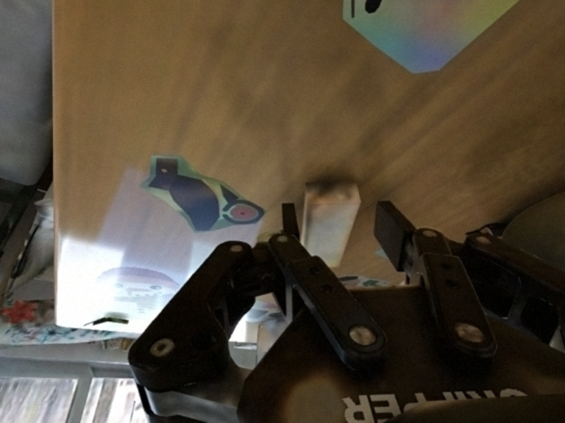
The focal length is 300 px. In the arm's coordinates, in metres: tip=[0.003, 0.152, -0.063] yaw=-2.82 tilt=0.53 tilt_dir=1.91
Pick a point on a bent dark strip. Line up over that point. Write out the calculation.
Bent dark strip: pixel (112, 322)
Going straight down, the gripper lands at: (332, 207)
Gap right in the picture ≈ -0.211 m
Gap up in the picture ≈ -0.189 m
Picture right, in the arm's axes = (cos(yaw), sin(yaw)) = (cos(-2.82), sin(-2.82)) = (-0.949, -0.316)
Picture up, in the arm's axes = (-sin(yaw), cos(yaw)) = (0.316, -0.949)
Move = gap right · picture right + gap up · picture up = -0.211 · (-0.949, -0.316) + (-0.189) · (0.316, -0.949) = (0.141, 0.246) m
Goal = tip + move = (0.003, 0.152) + (0.141, 0.246) = (0.144, 0.398) m
Length of the move = √(0.141² + 0.246²) = 0.284 m
Lined up already (within 0.02 m)? 0.284 ≥ 0.02, so no
